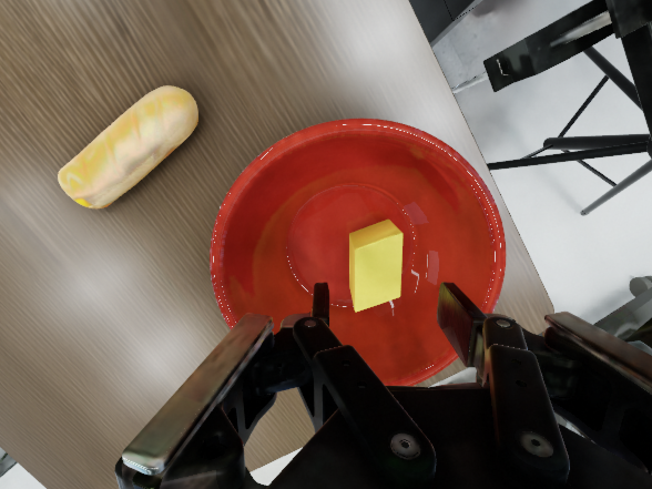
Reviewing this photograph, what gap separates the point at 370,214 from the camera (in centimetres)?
21.9

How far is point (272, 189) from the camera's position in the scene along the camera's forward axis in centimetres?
18.9

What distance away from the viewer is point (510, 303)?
242 mm

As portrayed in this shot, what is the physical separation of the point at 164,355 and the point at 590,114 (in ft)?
3.45

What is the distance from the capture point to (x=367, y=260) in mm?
187

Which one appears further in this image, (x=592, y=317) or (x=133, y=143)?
(x=592, y=317)

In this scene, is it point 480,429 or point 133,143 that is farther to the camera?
point 133,143

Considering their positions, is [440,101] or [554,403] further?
[440,101]

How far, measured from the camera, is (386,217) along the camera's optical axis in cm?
21.9

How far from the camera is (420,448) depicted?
65 millimetres

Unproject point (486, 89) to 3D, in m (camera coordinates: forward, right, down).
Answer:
(0.813, 0.391, -0.379)

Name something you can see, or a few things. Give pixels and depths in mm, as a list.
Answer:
- yellow bread roll (153, 132): 187 mm
- yellow block (367, 252): 186 mm

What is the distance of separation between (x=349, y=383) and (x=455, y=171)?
0.403ft

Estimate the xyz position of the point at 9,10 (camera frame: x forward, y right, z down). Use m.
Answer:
(0.189, -0.184, -0.136)

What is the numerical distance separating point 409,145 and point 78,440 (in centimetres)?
35.2

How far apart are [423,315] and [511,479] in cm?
15.5

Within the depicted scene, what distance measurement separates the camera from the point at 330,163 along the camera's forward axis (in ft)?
0.64

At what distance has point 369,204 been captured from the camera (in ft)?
0.71
